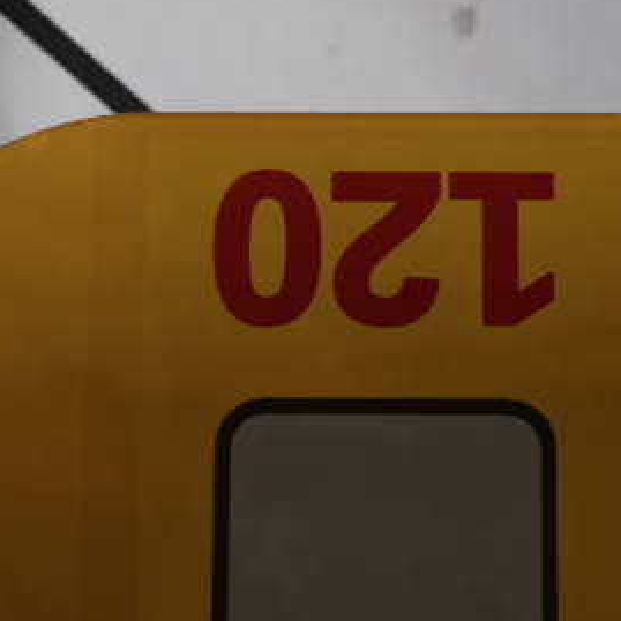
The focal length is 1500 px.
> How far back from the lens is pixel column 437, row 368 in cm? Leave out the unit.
8.0
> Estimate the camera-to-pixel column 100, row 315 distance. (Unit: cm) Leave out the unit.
8.1
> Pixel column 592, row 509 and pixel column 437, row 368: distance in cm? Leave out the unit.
1.1
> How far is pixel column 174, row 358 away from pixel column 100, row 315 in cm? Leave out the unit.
0.5
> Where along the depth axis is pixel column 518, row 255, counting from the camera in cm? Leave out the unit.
8.0
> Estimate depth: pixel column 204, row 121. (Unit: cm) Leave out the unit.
8.2
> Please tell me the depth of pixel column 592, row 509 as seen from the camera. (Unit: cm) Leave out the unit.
8.0
